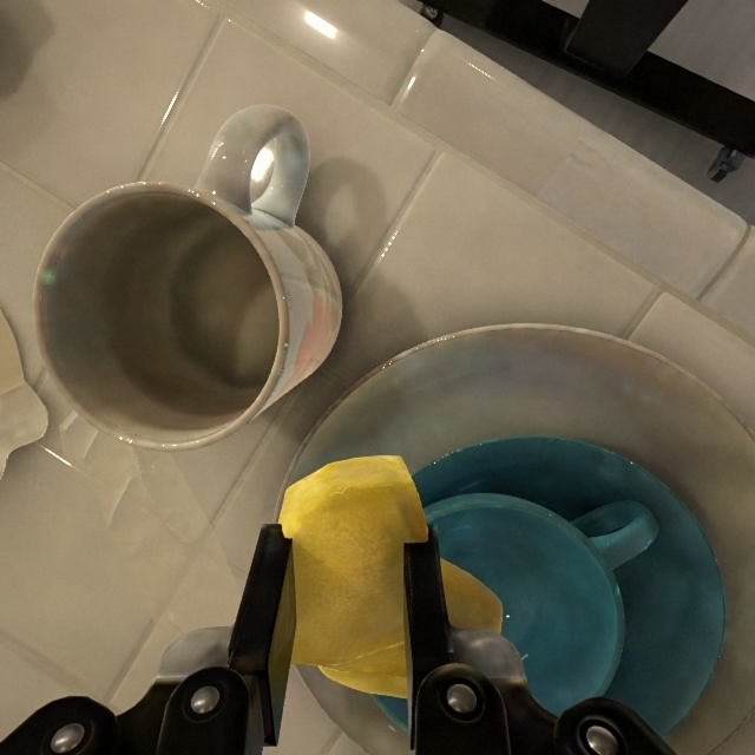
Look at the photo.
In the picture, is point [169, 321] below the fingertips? No.
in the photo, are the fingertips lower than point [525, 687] No.
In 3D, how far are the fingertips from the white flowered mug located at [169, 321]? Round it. ~18 cm.
